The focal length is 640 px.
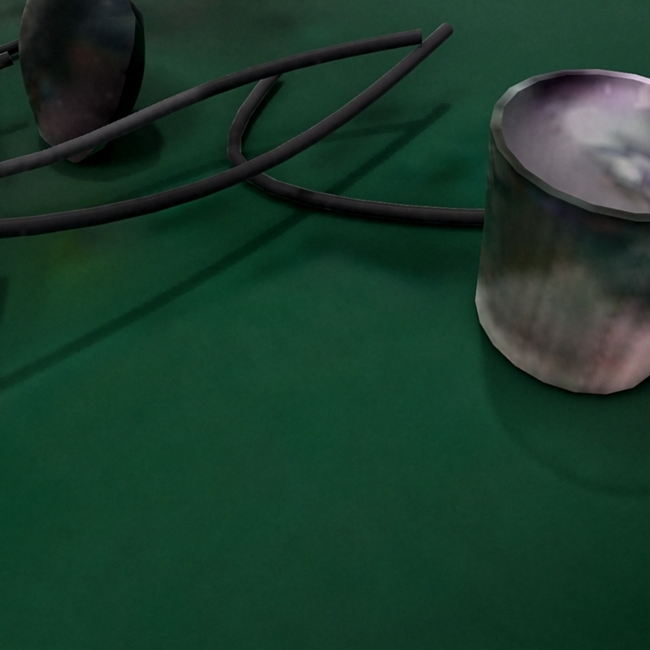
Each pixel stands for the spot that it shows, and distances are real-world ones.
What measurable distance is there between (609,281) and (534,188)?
0.080 ft

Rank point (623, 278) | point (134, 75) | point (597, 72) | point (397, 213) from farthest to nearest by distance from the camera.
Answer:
1. point (134, 75)
2. point (397, 213)
3. point (597, 72)
4. point (623, 278)

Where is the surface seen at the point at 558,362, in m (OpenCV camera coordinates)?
(0.056, 0.009, 0.155)

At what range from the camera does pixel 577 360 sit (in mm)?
151

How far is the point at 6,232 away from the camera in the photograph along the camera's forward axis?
0.166m

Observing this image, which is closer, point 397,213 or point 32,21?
point 397,213

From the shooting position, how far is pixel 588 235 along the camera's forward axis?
0.404 feet

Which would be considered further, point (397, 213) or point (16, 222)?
point (397, 213)

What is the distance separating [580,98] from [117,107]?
0.518ft

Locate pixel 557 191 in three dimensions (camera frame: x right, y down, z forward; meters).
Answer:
(0.045, -0.026, 0.123)

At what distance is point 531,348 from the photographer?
158mm

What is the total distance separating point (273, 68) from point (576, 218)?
5.63 inches

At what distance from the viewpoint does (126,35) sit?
0.223 meters

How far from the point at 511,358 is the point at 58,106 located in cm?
18.1

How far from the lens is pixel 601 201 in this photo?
171mm

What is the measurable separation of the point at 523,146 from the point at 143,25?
0.151 m

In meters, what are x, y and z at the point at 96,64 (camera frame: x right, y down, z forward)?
(-0.079, -0.090, 0.222)

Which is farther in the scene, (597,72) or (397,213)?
(397,213)

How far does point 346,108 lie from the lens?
8.40 inches

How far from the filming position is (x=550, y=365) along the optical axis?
6.19 inches

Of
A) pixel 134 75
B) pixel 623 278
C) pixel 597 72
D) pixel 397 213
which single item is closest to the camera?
pixel 623 278

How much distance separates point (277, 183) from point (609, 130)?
10.7 cm

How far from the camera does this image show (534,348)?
0.157 meters
